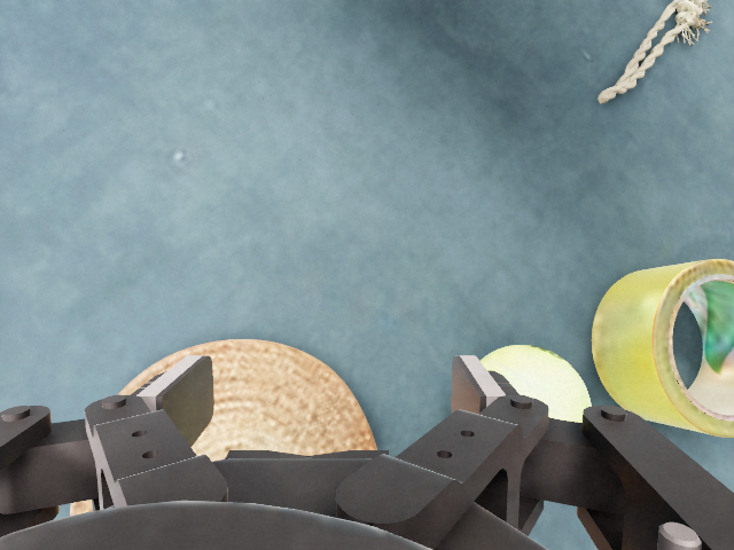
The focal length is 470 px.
Depth aside, aligning with the rope at [606, 95] needs a move of 17.5 cm to the right and 13.5 cm up.
The camera is separated from the rope at [606, 95] by 32.2 cm.
The frayed knot at [695, 20] is located 38.6 cm from the end effector's fingertips.
The Euclidean distance from the gripper fingertips to pixel [390, 273] is 12.9 cm.
Depth-wise, along the approach, pixel [427, 327] lies in front of the fingers by 12.2 cm.
Seen from the hand camera, aiming at pixel [85, 31] calls for a shift up.
The lateral shift required before the jaws line up with pixel [85, 31] is 14.2 cm to the left.
